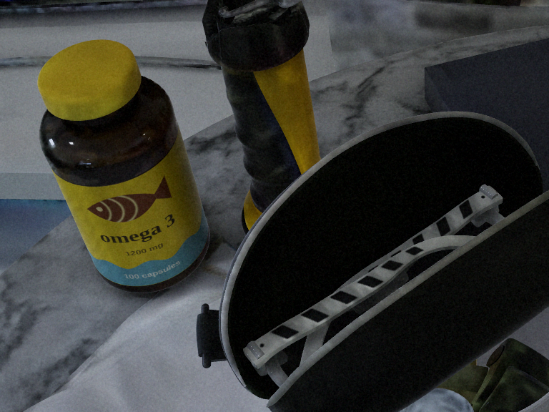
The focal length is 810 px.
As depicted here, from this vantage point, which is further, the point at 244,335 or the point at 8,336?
the point at 8,336

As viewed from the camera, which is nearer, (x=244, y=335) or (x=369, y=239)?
(x=244, y=335)

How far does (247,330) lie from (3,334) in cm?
27.6

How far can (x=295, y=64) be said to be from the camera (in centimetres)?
41.3

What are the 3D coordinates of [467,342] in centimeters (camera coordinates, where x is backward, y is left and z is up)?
(-26.2, -6.2, -4.4)

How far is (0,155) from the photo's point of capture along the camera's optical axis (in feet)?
2.867

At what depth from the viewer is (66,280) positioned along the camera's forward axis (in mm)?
560

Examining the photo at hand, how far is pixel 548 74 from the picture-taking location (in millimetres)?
589

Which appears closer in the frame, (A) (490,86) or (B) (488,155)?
(B) (488,155)

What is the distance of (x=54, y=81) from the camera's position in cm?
44.7

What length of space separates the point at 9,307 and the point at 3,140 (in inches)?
15.18

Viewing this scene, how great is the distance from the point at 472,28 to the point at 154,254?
390mm

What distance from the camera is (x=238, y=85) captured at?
0.414 meters

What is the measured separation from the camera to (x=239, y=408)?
471 millimetres

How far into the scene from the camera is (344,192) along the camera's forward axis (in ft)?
1.132

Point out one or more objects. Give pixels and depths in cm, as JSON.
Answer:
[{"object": "yellow capped supplement bottle", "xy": [128, 190], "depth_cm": 46.8}]

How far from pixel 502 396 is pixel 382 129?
0.420 ft

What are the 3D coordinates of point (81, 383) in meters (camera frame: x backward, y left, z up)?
(-0.500, 0.119, -0.109)
